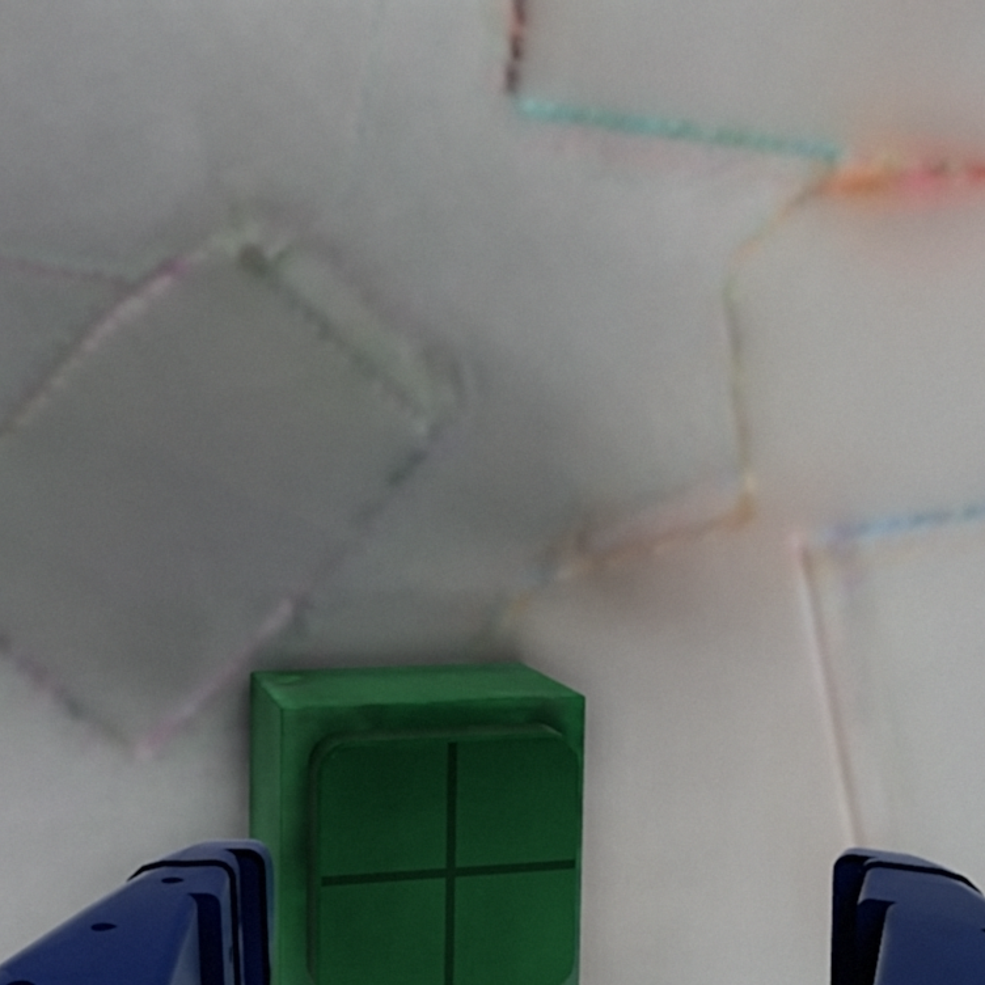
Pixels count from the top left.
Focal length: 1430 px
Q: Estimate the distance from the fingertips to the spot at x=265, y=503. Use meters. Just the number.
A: 0.049
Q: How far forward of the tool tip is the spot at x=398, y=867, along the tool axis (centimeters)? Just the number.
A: 1.4
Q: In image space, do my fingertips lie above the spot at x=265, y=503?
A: no
